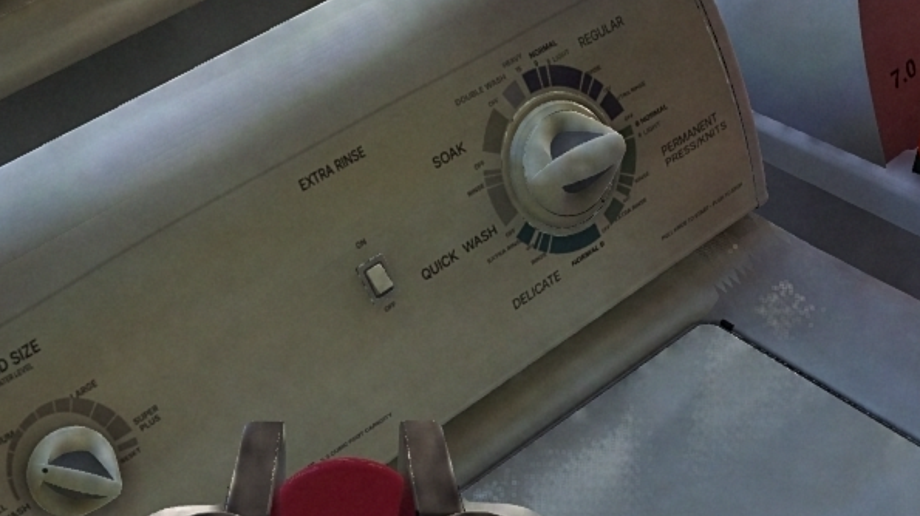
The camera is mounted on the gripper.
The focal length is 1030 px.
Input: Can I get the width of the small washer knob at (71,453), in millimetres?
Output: 38 millimeters.
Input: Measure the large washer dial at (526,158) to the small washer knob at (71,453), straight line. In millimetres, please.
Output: 260 millimeters.
